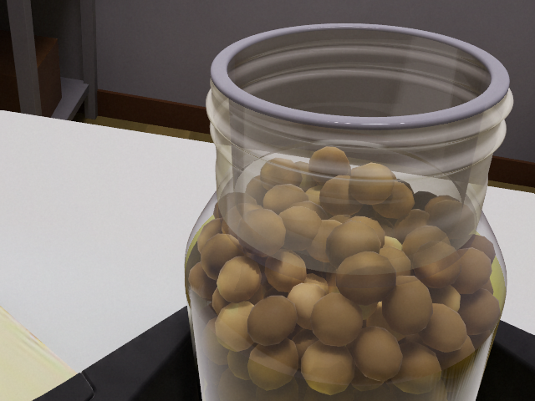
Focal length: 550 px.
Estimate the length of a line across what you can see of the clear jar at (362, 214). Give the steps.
Physical size: about 3.7 cm
Edges: (203, 209), (487, 218)
Apparent size = sqrt((487 - 203)^2 + (218 - 209)^2) = 284 px
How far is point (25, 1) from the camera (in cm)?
94.5
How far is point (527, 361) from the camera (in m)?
0.077
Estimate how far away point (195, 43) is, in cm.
143.0
